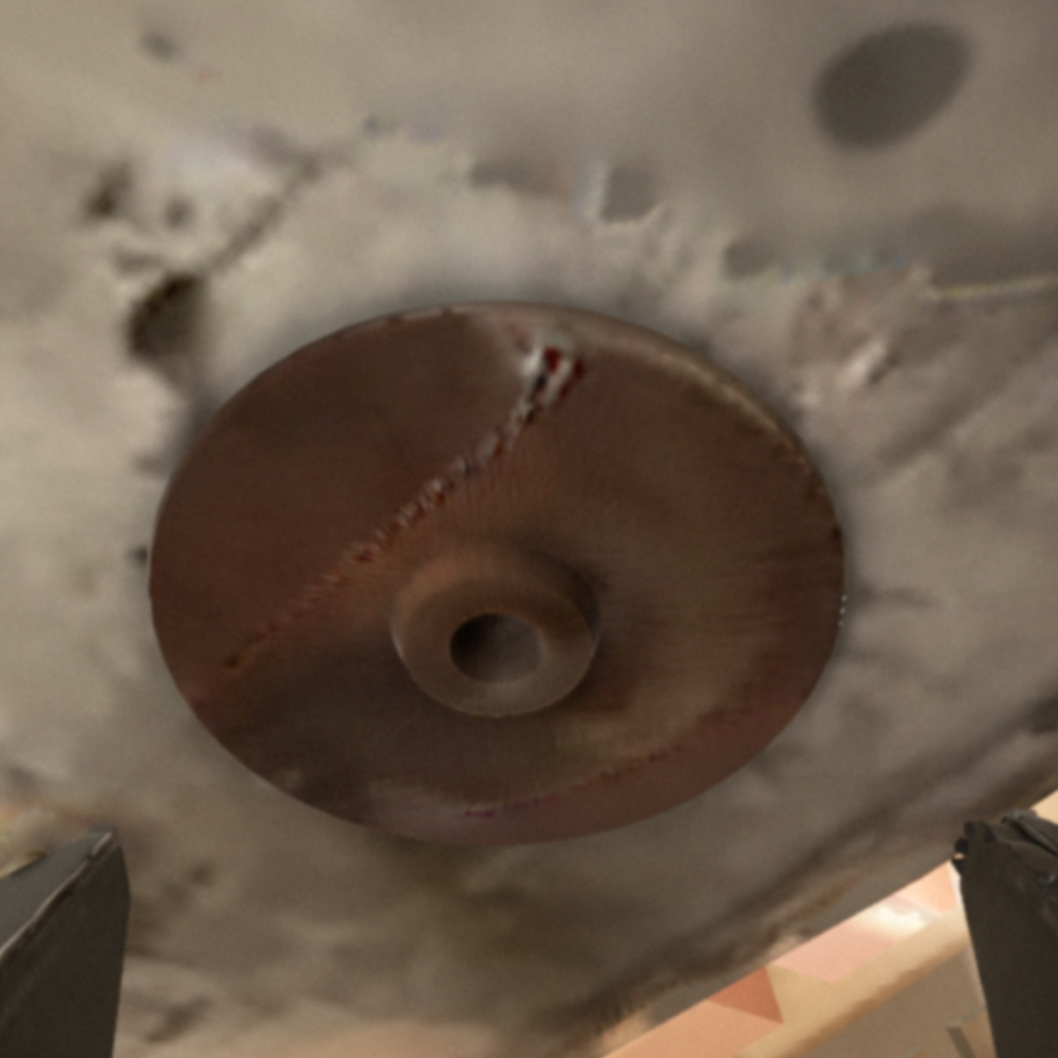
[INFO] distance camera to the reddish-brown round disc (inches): 4.7
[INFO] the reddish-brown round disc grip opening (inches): 2.3
